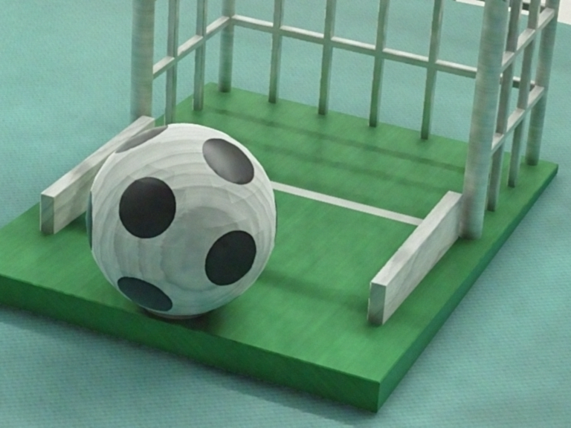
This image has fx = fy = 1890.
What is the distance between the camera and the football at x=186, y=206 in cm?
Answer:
Somewhere near 41.3 cm.
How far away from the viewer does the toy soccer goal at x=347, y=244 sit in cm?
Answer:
About 47.8 cm.
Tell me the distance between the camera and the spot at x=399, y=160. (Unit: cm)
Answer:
About 52.8 cm from the camera.
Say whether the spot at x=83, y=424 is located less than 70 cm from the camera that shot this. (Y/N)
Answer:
Y.
